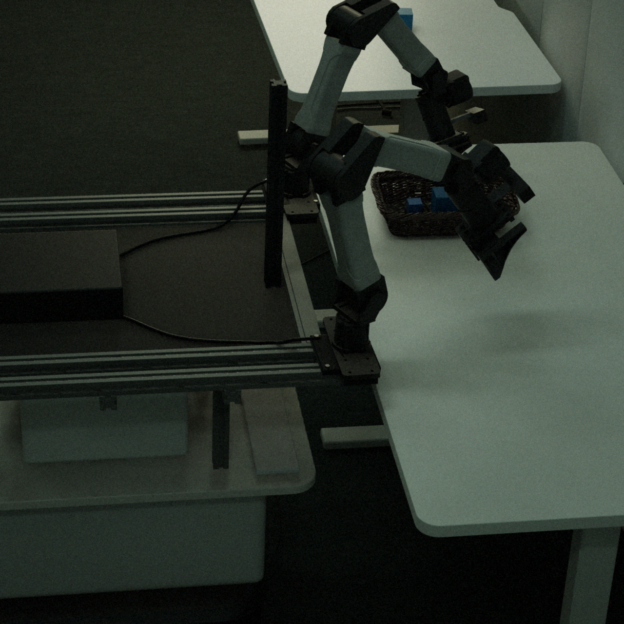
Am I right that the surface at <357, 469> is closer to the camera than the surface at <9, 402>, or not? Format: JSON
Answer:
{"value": false}
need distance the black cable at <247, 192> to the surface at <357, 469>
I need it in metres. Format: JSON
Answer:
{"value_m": 0.91}
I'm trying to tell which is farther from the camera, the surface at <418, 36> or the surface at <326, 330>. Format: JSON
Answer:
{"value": "surface at <418, 36>"}
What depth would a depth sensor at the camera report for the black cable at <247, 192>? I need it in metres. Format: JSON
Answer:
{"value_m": 3.64}
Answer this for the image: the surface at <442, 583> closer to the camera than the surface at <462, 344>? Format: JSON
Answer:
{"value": false}
